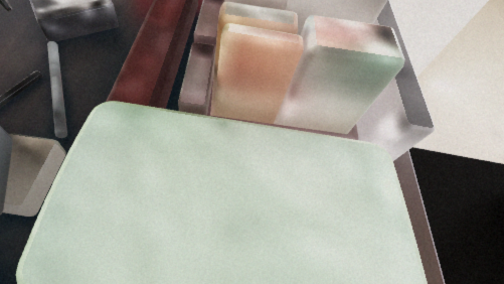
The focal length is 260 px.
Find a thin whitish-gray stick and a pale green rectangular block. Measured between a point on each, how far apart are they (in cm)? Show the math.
Thin whitish-gray stick: at (59, 110), depth ≈ 16.0 cm
Pale green rectangular block: at (189, 231), depth ≈ 9.4 cm
Gap in the image plane ≈ 10.3 cm
Depth gap = 16.0 − 9.4 = 6.6 cm
Straight-line distance = √(gap in the image plane² + depth gap²) = √(10.3² + 6.6²) = 12.2 cm
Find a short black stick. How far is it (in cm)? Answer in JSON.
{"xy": [30, 78], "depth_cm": 17.3}
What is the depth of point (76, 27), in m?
0.195
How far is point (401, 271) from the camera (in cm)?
9.2
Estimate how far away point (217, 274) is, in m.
0.088
